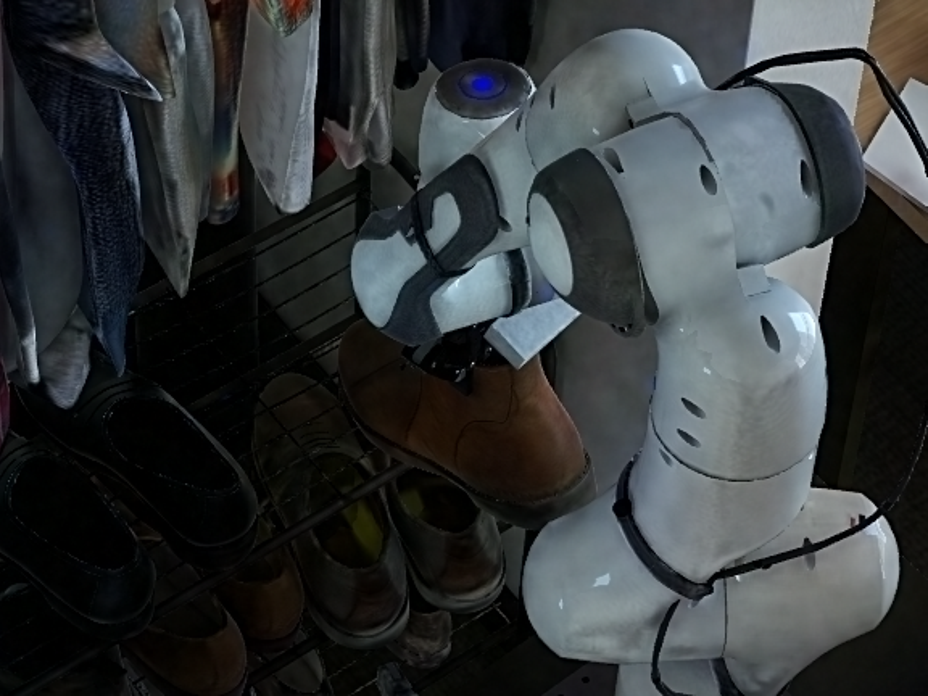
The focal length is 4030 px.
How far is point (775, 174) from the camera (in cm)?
249.8
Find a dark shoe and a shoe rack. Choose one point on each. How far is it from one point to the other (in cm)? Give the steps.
Dark shoe: at (120, 429), depth ≈ 351.4 cm
Shoe rack: at (282, 538), depth ≈ 346.7 cm
Gap across the image ≈ 17.0 cm
Depth gap = 351.4 - 346.7 = 4.7 cm
Straight-line distance = √(gap across the image² + depth gap²) = √(17.0² + 4.7²) = 17.6 cm
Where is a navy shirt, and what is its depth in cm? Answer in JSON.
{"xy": [103, 174], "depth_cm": 296.4}
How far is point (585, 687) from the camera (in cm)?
312.1
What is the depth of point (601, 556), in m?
2.683
